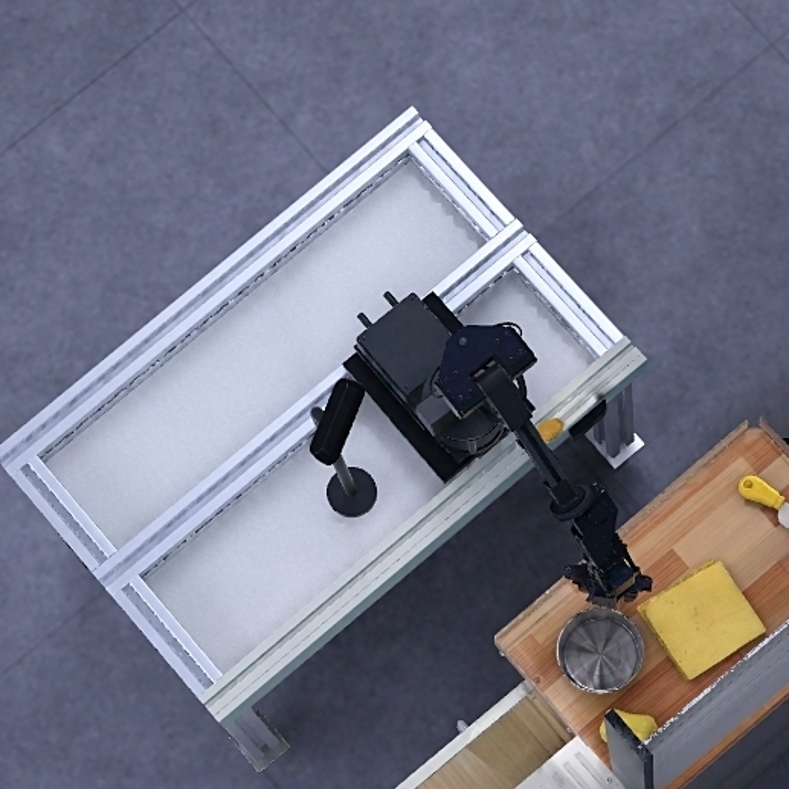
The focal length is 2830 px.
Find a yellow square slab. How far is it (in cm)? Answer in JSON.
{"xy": [707, 635], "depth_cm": 326.2}
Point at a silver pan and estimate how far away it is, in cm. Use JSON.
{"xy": [582, 650], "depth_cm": 327.3}
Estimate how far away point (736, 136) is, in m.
3.981
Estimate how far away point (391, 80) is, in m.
4.035
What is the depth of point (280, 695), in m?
3.825
